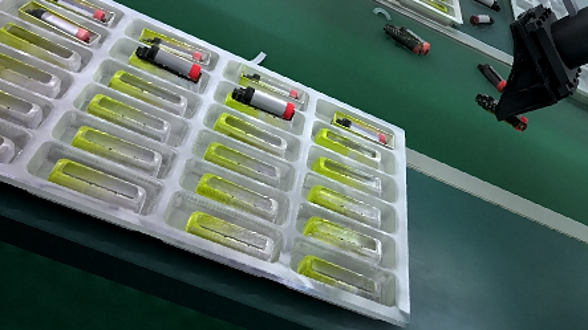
camera to the surface at (550, 40) distance pls
Write numbers in words. seven hundred sixty millimetres
Give the 3D distance separating the surface at (187, 220) and the surface at (566, 78). Write numbers in words. four hundred twenty-five millimetres
The surface at (566, 78) is further than the surface at (219, 210) by how much? Write numbers in words. one hundred seventeen millimetres
Of the surface at (187, 220) and the surface at (556, 82), which lies nearer to the camera? the surface at (187, 220)
